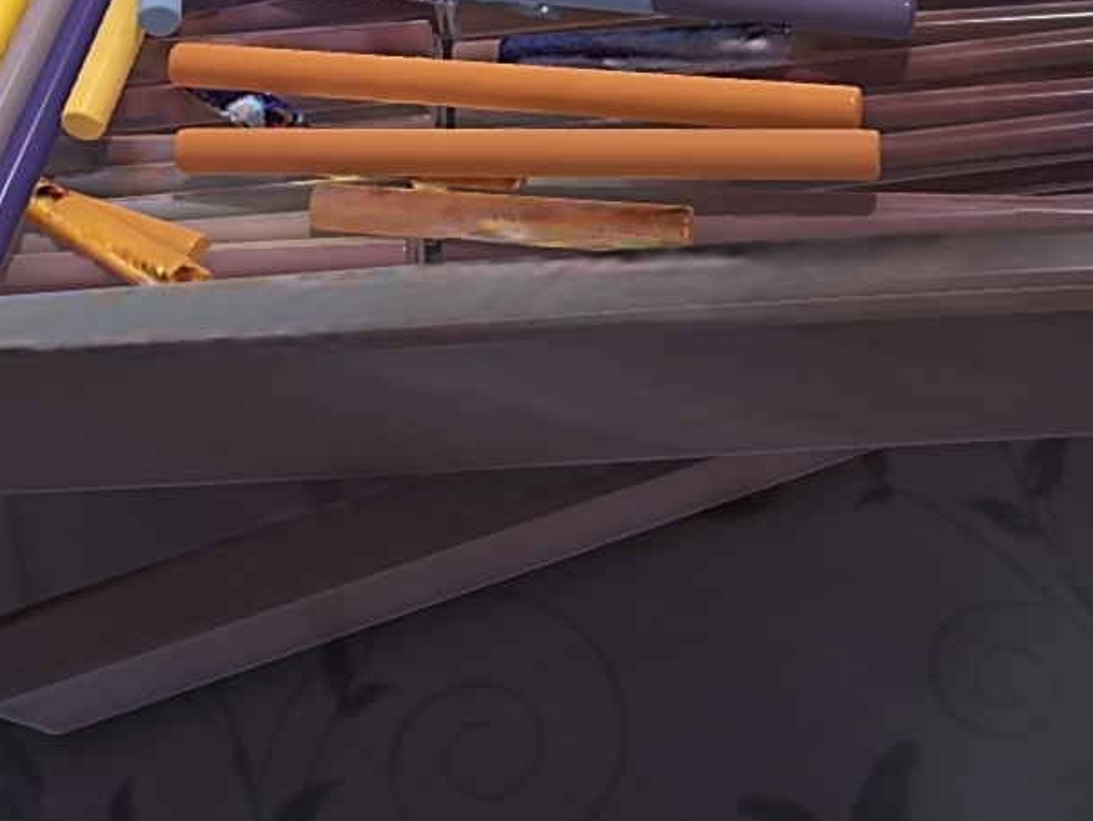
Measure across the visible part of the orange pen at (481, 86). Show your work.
Actual size: about 12.3 cm
Edge pixels: (169, 66), (860, 111)
Size in pixels = sqrt((860 - 169)^2 + (111 - 66)^2) = 692 px
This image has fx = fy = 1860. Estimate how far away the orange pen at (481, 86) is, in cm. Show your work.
Distance from the camera = focal length * actual size / size in pixels = 1860 * 12.3 / 692 = 33.1 cm
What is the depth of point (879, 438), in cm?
29.1
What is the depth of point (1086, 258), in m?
0.23
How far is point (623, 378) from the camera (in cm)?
27.5
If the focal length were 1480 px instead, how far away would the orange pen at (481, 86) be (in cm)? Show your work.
Distance from the camera = focal length * actual size / size in pixels = 1480 * 12.3 / 692 = 26.3 cm
